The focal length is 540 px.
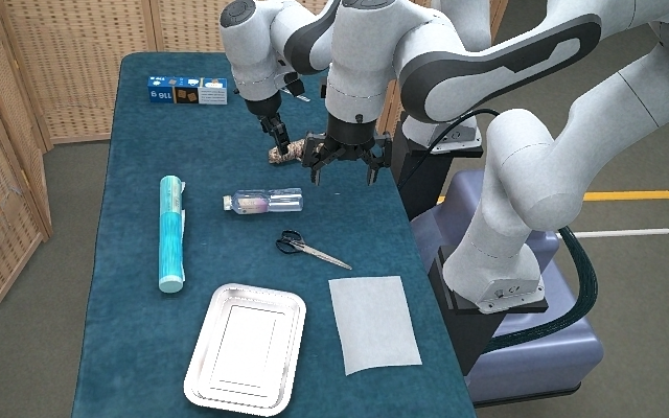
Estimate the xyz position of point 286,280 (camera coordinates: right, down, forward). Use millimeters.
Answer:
(-102, 153, 1158)

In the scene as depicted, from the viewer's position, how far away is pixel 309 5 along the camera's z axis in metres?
2.085

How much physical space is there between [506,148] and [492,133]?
0.058m

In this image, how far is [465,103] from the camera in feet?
2.229

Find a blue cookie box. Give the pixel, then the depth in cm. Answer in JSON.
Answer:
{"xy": [197, 89], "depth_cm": 149.5}

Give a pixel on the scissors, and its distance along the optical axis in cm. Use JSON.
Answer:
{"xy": [297, 248], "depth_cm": 121.0}

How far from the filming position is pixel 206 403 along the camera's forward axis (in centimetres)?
94.1

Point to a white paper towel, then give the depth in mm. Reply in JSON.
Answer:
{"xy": [370, 325], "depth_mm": 1104}

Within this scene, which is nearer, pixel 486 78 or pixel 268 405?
pixel 486 78

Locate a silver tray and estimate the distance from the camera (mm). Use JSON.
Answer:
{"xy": [270, 330], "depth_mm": 1071}

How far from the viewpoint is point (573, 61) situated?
0.689 m

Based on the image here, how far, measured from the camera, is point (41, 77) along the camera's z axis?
213.2cm

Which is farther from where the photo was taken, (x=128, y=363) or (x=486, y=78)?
(x=128, y=363)

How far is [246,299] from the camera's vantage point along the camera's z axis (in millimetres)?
1113

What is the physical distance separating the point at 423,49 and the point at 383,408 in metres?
0.646

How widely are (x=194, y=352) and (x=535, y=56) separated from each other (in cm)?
75.8

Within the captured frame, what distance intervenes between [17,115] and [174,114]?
80.7 cm

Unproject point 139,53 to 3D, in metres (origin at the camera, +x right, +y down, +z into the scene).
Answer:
(-0.600, -0.478, 1.667)

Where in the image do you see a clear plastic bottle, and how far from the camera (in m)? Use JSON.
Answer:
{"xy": [285, 199], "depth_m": 1.253}

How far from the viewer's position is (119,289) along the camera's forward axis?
109.8 centimetres

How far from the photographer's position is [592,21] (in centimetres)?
65.8

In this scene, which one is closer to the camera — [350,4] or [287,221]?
[350,4]
